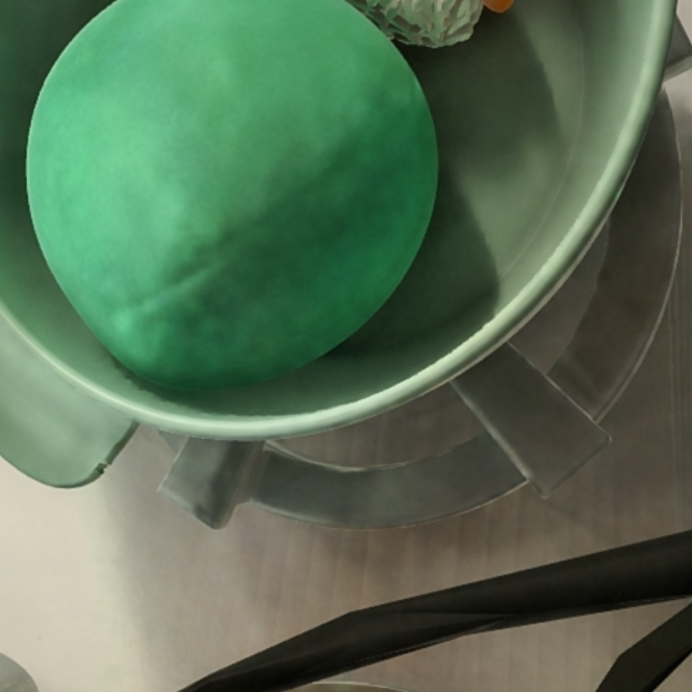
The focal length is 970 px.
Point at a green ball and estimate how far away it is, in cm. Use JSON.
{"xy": [287, 135], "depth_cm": 13.2}
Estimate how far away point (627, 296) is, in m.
0.19
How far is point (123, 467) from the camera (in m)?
0.24
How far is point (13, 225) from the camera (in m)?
0.17
